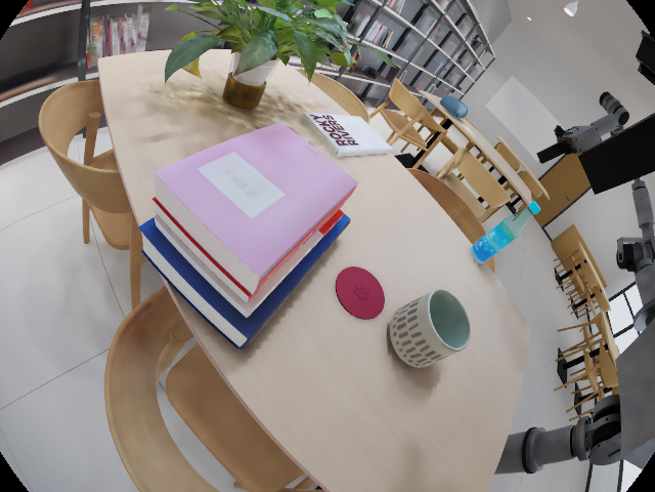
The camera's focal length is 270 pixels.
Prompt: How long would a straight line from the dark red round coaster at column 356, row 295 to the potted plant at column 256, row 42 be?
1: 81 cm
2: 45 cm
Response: 2

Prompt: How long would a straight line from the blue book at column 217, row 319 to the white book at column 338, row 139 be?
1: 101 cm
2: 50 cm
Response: 2

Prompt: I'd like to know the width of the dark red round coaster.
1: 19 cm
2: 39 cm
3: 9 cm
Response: 3

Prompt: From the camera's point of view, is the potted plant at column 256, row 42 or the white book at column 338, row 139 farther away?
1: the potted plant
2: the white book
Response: 2

